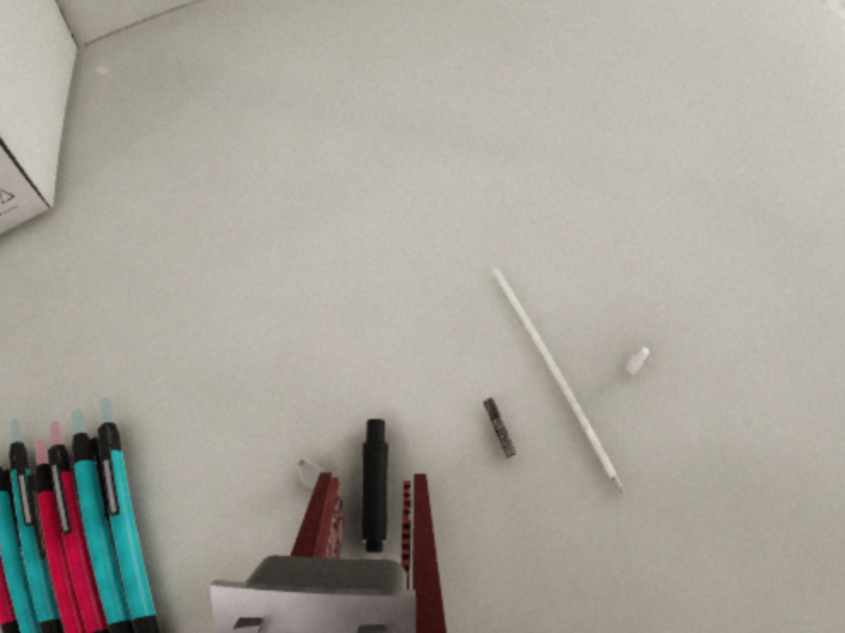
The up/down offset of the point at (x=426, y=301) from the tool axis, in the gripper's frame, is 4.0 cm up.
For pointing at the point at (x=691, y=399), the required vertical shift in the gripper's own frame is up.
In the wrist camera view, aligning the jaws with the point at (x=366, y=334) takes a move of 0.7 cm left and 3.0 cm up.
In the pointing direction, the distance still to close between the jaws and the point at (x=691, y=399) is 4.9 cm.
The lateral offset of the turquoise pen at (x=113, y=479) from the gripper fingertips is 10.2 cm left.
